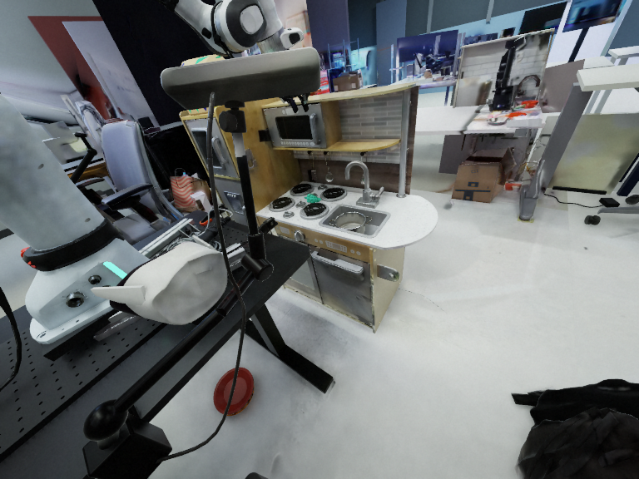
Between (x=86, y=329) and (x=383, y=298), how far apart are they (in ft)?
3.310

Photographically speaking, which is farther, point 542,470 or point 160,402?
point 542,470

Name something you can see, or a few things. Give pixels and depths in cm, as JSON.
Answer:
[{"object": "silver metal pot", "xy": [344, 219], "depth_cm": 99.2}, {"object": "microwave door", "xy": [295, 131], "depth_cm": 97.6}, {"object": "big carton", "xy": [482, 167], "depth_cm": 168.8}, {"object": "dishwasher door", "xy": [353, 288], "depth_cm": 101.4}]

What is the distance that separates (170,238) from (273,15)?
2.208 ft

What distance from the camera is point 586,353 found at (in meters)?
0.907

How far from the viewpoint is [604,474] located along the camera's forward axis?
453 mm

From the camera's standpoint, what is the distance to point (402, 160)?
2.971 feet

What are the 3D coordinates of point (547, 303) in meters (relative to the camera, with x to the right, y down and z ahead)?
(1.103, 0.313, 1.091)

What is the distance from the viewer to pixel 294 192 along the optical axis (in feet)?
3.948

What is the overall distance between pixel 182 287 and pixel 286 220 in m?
0.664

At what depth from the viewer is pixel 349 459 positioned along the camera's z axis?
0.778 metres

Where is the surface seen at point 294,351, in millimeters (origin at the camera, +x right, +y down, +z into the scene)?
(-117, 535, 1075)

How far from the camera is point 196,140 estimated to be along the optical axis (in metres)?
1.012

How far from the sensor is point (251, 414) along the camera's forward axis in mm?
931

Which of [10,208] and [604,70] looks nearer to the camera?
[10,208]

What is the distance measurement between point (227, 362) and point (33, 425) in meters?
0.842

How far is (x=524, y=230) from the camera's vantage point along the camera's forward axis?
4.929 feet

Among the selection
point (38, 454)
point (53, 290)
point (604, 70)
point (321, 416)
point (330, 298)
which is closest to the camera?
point (38, 454)
